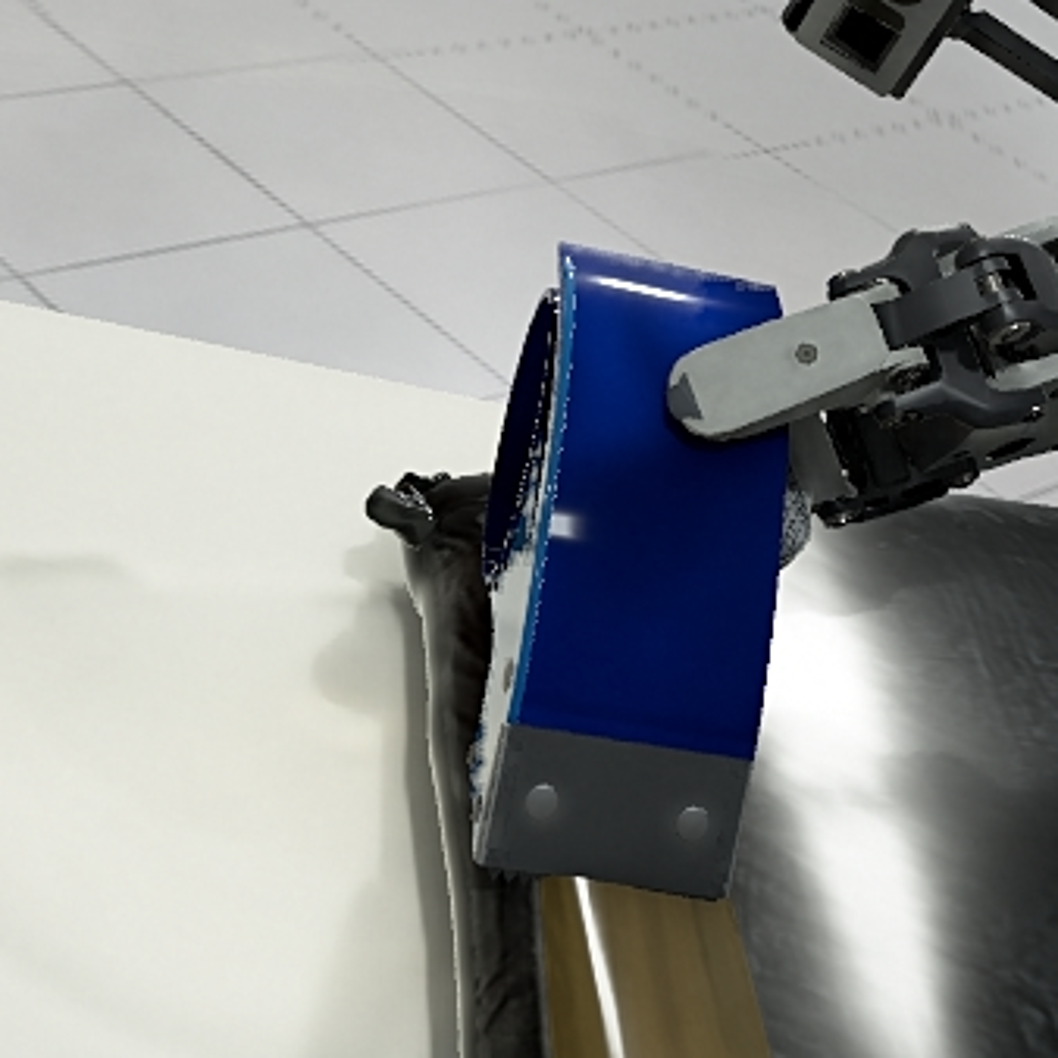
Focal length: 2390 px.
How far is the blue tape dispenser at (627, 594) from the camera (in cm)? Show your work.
True span ≈ 14.7 cm
Opposite edges: (603, 882), (656, 260)
Apparent span = √((656 − 603)² + (882 − 260)²) = 624 px
Distance = focal length × true span ÷ apparent span = 2390 × 14.7 ÷ 624 = 56.3 cm
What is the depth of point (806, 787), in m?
0.575
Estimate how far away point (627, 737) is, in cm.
52.7
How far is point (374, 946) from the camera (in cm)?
56.8
